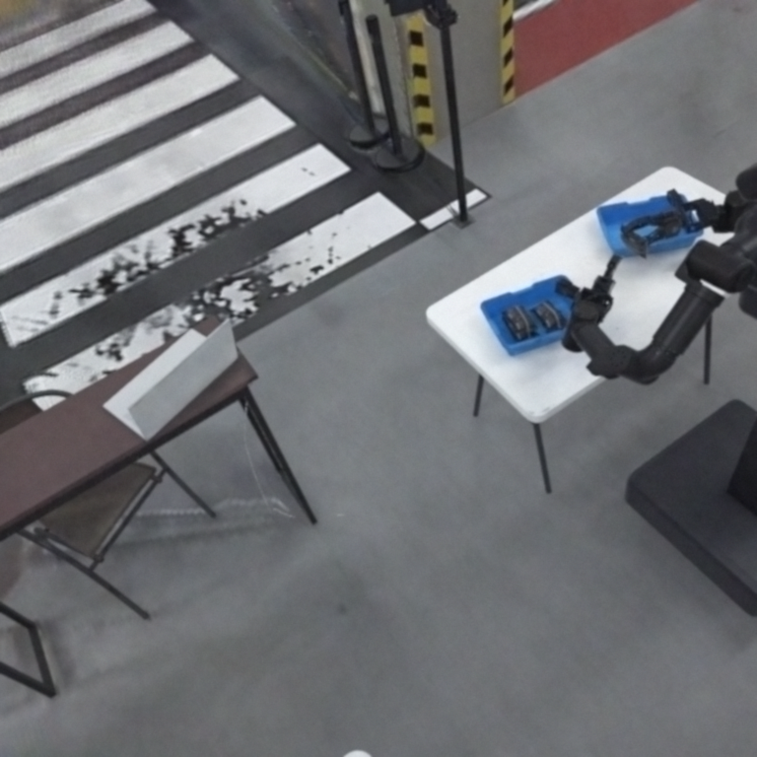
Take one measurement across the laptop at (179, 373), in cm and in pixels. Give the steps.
Physical span ≈ 44.9 cm
Edge pixels: (124, 423), (231, 327)
Span in the image = √((231 − 124)² + (423 − 327)²) = 144 px
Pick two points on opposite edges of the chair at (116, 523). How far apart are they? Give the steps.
Physical span ≈ 48.9 cm
Edge pixels: (83, 573), (161, 457)
Span in the image = √((161 − 83)² + (573 − 457)²) = 140 px
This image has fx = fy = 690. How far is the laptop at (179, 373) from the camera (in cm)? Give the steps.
Distance = focal length × physical span / span in the image = 690 × 44.9 / 144 = 215.1 cm
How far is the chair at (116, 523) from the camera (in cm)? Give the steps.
Distance = focal length × physical span / span in the image = 690 × 48.9 / 140 = 241.0 cm
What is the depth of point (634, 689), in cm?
228.8
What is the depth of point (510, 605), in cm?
252.5
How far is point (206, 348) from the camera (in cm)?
198.7
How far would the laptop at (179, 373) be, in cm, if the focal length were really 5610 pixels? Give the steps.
Distance = focal length × physical span / span in the image = 5610 × 44.9 / 144 = 1749.2 cm
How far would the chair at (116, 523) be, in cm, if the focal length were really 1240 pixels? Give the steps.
Distance = focal length × physical span / span in the image = 1240 × 48.9 / 140 = 433.1 cm
